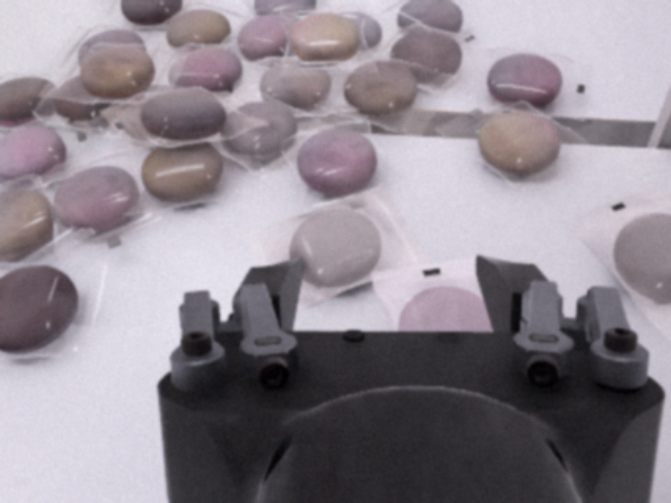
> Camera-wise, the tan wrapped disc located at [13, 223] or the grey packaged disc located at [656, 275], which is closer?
the grey packaged disc
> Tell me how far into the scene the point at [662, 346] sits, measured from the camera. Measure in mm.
302 millimetres
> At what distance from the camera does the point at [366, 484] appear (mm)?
74 millimetres
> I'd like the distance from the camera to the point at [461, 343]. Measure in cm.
14 centimetres
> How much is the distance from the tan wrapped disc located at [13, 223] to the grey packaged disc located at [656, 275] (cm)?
32 centimetres
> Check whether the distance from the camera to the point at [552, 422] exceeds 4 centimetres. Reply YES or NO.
YES
